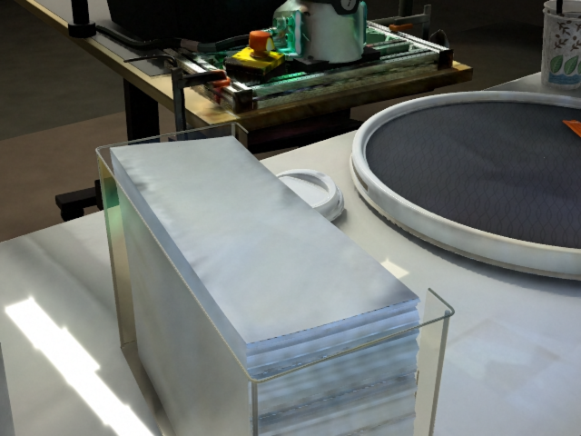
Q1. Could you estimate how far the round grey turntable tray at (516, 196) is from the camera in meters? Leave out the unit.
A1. 0.799

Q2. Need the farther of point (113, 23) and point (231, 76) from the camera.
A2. point (113, 23)

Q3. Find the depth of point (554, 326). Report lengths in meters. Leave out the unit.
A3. 0.629

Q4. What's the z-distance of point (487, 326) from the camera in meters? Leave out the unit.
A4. 0.628

